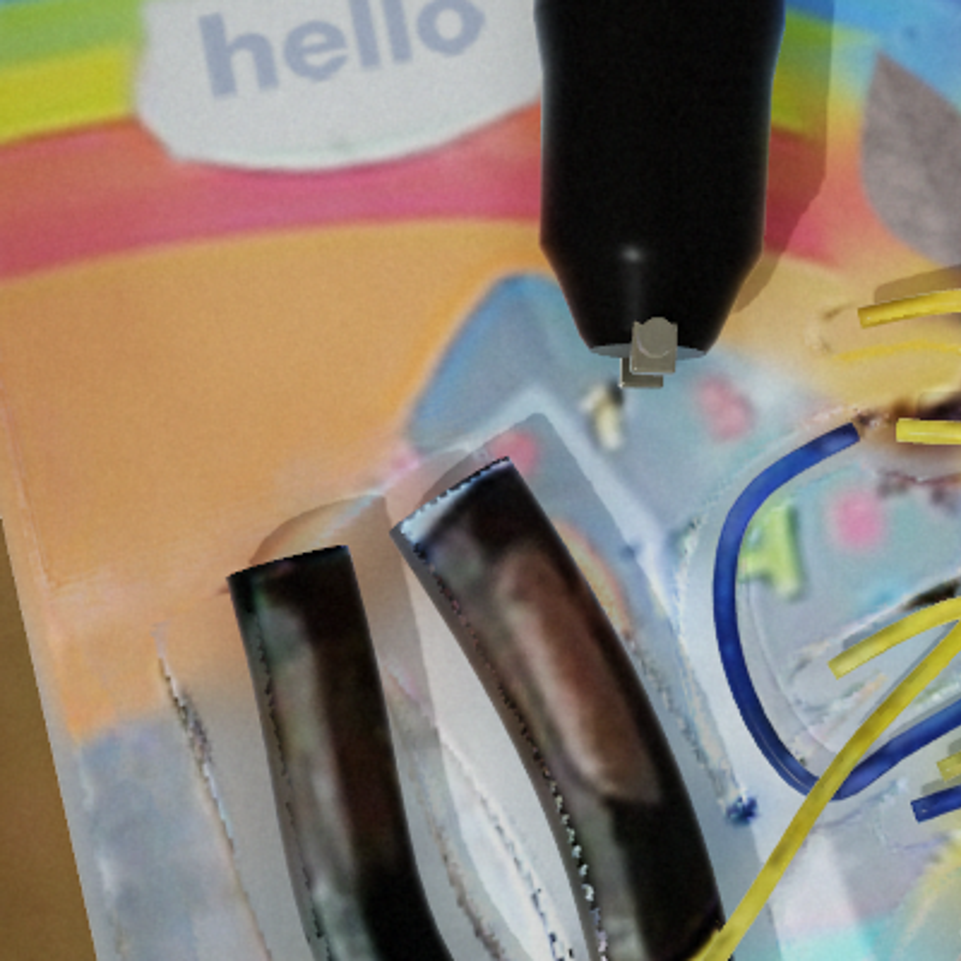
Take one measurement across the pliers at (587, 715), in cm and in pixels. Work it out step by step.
True size ≈ 1.9 cm
Edge pixels: (515, 749), (643, 689)
Size in the image = √((643 - 515)² + (749 - 689)²) = 141 px
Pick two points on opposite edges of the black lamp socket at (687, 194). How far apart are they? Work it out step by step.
True size ≈ 3.1 cm
Edge pixels: (541, 194), (766, 194)
Size in the image = 766 - 541 = 225 px
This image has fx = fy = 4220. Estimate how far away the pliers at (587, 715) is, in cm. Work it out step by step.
Distance = focal length · true size / size in the image = 4220 · 1.9 / 141 = 56.9 cm
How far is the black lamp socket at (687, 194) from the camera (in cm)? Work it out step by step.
Distance = focal length · true size / size in the image = 4220 · 3.1 / 225 = 58.1 cm
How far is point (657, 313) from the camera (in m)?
0.57
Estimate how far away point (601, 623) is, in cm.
57.8
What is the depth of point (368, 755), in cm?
57.2
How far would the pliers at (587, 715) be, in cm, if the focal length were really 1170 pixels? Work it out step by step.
Distance = focal length · true size / size in the image = 1170 · 1.9 / 141 = 15.8 cm
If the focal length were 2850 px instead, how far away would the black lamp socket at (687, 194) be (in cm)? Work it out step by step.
Distance = focal length · true size / size in the image = 2850 · 3.1 / 225 = 39.3 cm
